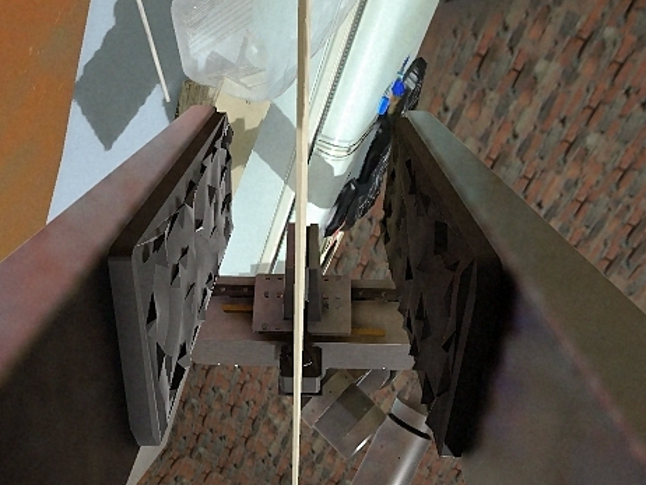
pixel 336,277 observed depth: 33.6 centimeters
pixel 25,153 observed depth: 37.5 centimeters
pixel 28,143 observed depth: 37.3 centimeters
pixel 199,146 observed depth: 6.9 centimeters
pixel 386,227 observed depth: 9.2 centimeters
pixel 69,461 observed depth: 3.6 centimeters
